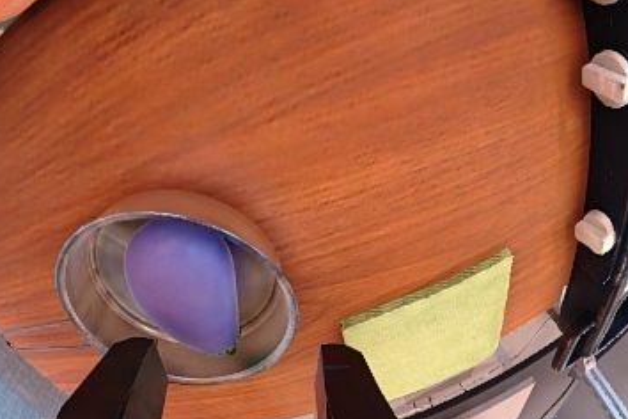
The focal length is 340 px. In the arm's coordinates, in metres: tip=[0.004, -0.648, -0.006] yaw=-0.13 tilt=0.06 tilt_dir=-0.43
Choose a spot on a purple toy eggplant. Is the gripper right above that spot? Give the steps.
Purple toy eggplant: at (190, 308)
Where the gripper would land: (240, 257)
Error right in the image ≈ -0.014 m
Error up in the image ≈ 0.008 m (measured in the arm's xy plane; from this camera angle, the point appears below the landing spot)
Image right, in the arm's axes = (cos(yaw), sin(yaw)) = (cos(-0.13), sin(-0.13)) = (0.992, -0.130)
Image up, in the arm's axes = (-sin(yaw), cos(yaw)) = (0.130, 0.992)
Move = error right × image right + error up × image up = -0.014 × (0.992, -0.130) + 0.008 × (0.130, 0.992) = (-0.013, 0.010) m
Target = tip + move = (0.004, -0.648) + (-0.013, 0.010) = (-0.009, -0.638) m
Length of the move = √((-0.013)² + 0.010²) = 0.016 m
Lined up (within 0.02 m)? 0.016 < 0.02, so yes
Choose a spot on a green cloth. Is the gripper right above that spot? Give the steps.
Green cloth: at (446, 325)
Where the gripper would land: (240, 257)
Error right in the image ≈ 0.112 m
Error up in the image ≈ -0.057 m
Image right, in the arm's axes = (cos(yaw), sin(yaw)) = (cos(-0.13), sin(-0.13)) = (0.992, -0.130)
Image up, in the arm's axes = (-sin(yaw), cos(yaw)) = (0.130, 0.992)
Move = error right × image right + error up × image up = 0.112 × (0.992, -0.130) + (-0.057) × (0.130, 0.992) = (0.104, -0.071) m
Target = tip + move = (0.004, -0.648) + (0.104, -0.071) = (0.108, -0.719) m
Length of the move = √(0.104² + (-0.071)²) = 0.126 m
Lined up (within 0.02 m)? 0.126 ≥ 0.02, so no
